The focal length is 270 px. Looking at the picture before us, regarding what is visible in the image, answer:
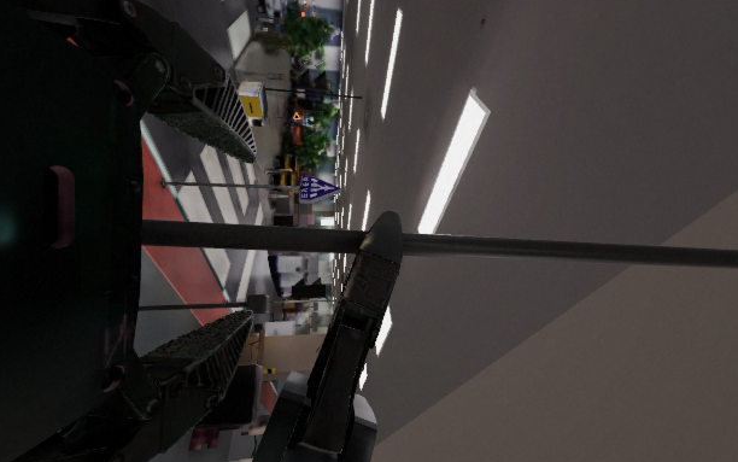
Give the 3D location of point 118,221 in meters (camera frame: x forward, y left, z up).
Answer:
(0.064, 0.060, 0.002)

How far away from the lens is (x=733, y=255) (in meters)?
0.252

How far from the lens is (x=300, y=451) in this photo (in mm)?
135

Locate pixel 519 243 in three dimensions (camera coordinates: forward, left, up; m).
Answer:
(0.220, -0.120, -0.010)

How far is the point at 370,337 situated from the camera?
0.500 feet

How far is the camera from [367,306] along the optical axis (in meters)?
0.153

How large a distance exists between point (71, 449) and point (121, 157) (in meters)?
0.080

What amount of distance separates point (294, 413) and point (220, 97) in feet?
0.508

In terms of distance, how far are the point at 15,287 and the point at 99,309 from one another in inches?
0.61

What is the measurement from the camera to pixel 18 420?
0.154 ft

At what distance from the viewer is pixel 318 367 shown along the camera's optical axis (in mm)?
158

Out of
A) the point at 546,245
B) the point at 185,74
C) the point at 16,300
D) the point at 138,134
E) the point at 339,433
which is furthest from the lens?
the point at 546,245

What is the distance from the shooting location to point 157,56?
0.297 feet

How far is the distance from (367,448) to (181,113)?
176mm

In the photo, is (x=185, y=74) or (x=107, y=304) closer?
(x=107, y=304)

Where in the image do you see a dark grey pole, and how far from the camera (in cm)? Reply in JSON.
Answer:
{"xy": [474, 247], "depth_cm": 21.2}

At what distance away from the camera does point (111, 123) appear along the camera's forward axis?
62mm

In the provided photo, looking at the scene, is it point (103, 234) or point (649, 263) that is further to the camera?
point (649, 263)
